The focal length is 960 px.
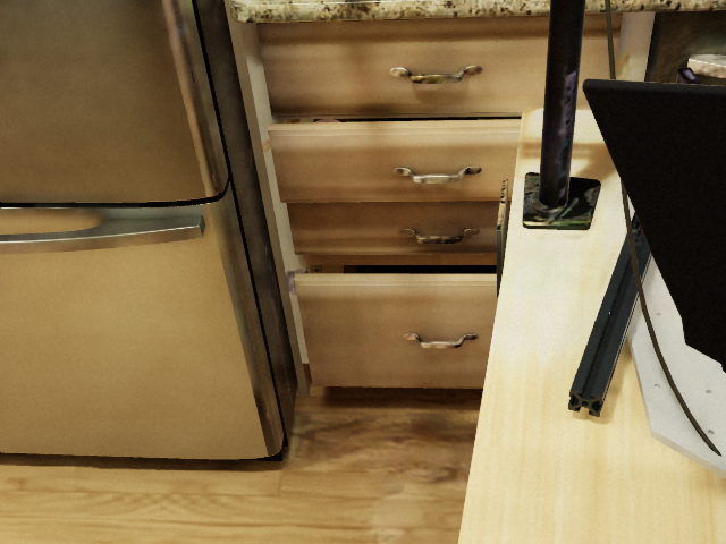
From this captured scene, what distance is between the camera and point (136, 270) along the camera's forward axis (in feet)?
4.666

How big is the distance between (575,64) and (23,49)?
68.8 cm

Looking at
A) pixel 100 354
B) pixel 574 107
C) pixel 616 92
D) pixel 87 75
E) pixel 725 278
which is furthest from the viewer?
pixel 100 354

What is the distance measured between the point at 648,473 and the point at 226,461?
1.231 meters

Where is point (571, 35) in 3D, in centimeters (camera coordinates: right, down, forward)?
(17.5, -19.8, 80.6)

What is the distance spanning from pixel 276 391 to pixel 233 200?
463 mm

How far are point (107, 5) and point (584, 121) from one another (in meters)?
0.561

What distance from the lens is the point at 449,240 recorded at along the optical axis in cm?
153.1

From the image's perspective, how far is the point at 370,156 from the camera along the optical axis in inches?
55.18

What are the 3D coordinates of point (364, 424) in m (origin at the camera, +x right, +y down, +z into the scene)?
(0.003, 0.298, 1.876)

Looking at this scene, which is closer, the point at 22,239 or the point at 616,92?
the point at 616,92

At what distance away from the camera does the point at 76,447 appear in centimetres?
177.2

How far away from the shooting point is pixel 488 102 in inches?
53.63

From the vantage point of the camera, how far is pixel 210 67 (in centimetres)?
124.7

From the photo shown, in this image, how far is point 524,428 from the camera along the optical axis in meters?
0.761

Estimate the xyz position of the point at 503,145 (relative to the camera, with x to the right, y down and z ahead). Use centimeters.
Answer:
(20.0, -18.0, 137.0)

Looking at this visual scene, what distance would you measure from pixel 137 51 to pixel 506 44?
0.486 meters

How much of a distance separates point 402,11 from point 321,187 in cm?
31.6

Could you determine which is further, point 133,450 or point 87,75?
point 133,450

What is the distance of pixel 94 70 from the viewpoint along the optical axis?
1.176 metres

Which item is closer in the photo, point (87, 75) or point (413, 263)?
point (87, 75)

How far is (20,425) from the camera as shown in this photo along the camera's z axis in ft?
5.701

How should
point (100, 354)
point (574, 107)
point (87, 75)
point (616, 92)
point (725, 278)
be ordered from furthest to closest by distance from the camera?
point (100, 354), point (87, 75), point (574, 107), point (725, 278), point (616, 92)
